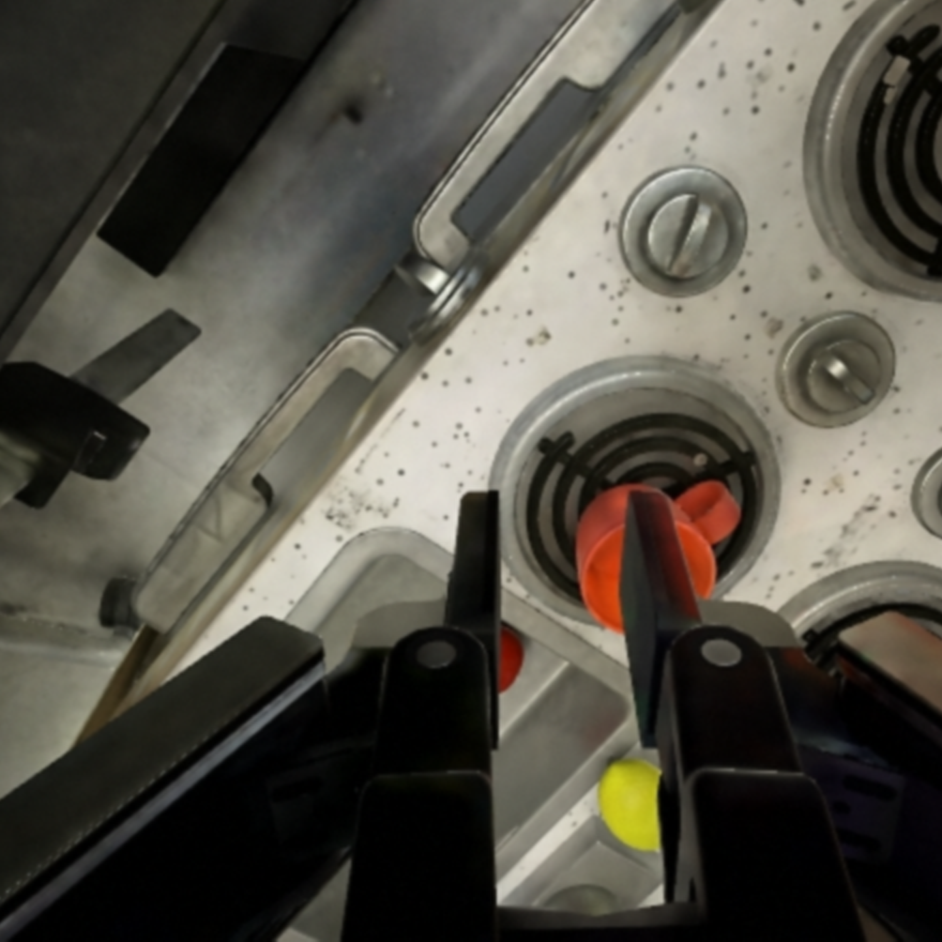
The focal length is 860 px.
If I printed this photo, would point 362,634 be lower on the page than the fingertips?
yes
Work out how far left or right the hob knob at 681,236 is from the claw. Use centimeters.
right: 5.4
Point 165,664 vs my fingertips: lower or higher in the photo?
lower
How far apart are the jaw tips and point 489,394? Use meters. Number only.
0.231
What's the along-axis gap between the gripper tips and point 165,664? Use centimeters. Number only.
24.2
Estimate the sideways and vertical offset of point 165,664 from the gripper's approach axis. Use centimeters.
left: 20.2 and down: 23.3
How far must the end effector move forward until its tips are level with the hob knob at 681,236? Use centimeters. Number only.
21.6
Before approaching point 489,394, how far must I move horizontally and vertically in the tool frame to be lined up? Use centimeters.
left: 2.4 and down: 6.6
